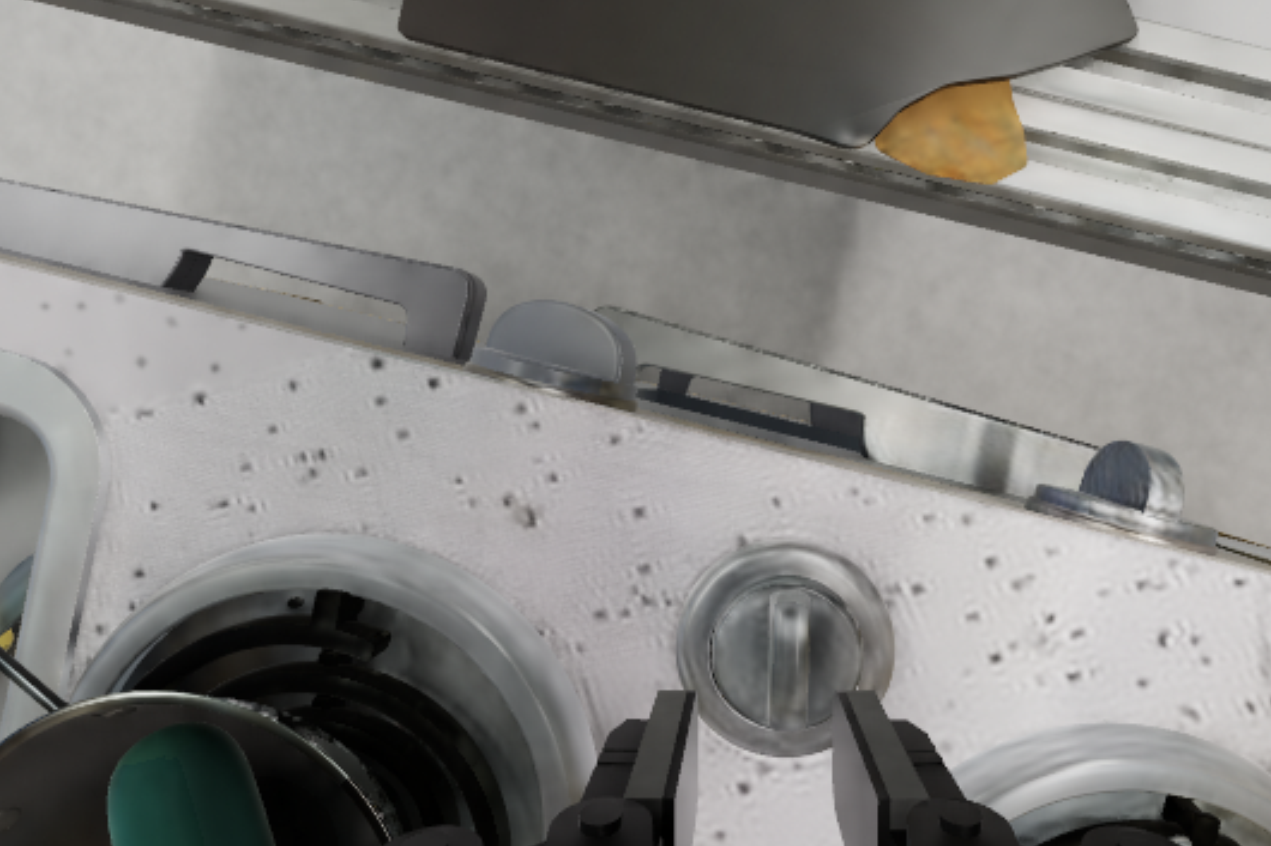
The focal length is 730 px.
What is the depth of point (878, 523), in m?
0.183
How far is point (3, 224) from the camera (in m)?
0.319
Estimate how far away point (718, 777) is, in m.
0.187
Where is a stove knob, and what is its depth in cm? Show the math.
Position in the image: (785, 624)
Opposite edges: (787, 575), (787, 732)
Size in the image = 732 − 575 = 157 px
Actual size ≈ 3.5 cm
Depth = focal length × actual size ÷ size in the image = 730 × 3.5 ÷ 157 = 16.3 cm
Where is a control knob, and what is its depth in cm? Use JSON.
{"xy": [1123, 499], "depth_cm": 23.0}
